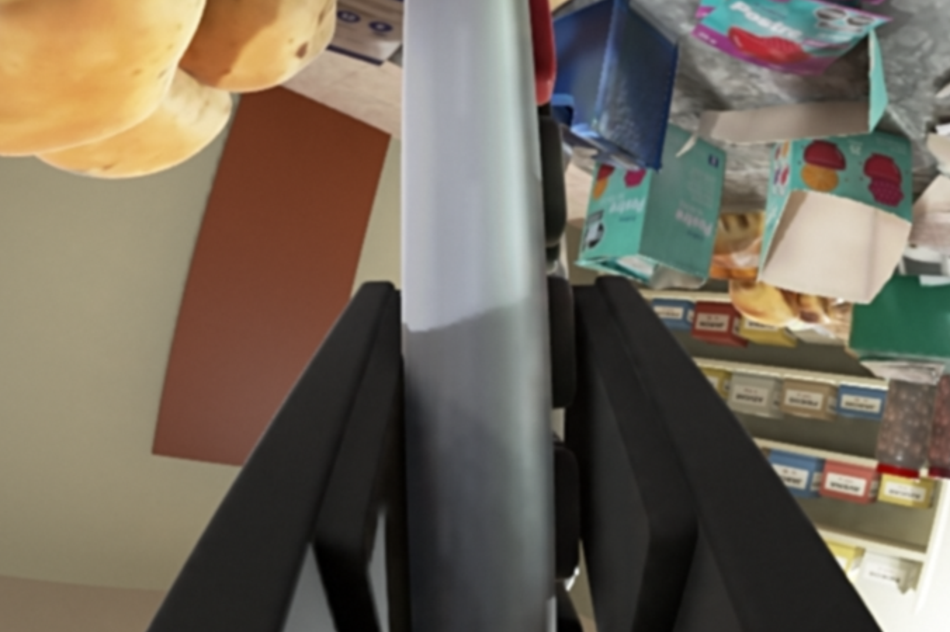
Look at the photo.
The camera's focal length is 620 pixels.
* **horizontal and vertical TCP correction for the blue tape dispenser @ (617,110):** Right 8 cm and up 1 cm
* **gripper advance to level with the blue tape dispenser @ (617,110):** 31 cm
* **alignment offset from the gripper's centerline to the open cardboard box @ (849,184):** Right 28 cm and down 3 cm
